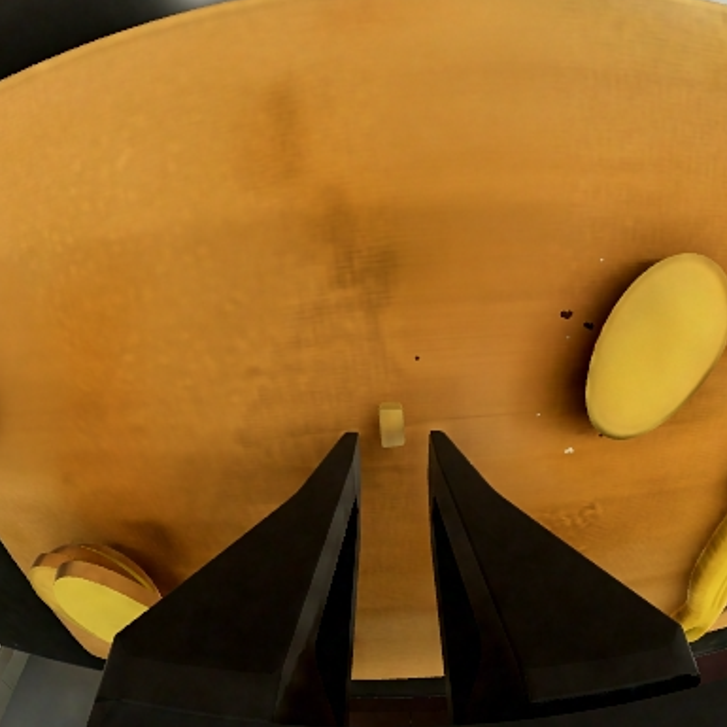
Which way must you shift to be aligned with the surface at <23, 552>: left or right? Left
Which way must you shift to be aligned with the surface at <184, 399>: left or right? Left
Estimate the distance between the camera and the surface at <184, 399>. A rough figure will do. 12cm
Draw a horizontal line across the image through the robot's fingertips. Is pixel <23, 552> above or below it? Below
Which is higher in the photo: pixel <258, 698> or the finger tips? The finger tips
